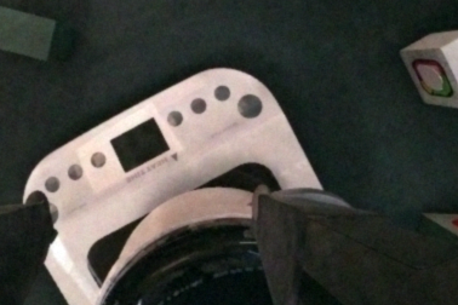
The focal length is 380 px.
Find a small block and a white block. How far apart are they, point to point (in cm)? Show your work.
Small block: at (39, 35), depth ≈ 19.2 cm
White block: at (453, 74), depth ≈ 19.6 cm
Gap across the image ≈ 21.4 cm
Depth gap = 19.6 − 19.2 = 0.4 cm
Distance = √(gap across the image² + depth gap²) = √(21.4² + 0.4²) = 21.4 cm
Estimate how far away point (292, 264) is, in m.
0.067
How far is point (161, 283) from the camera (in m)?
0.132
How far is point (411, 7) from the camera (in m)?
0.229
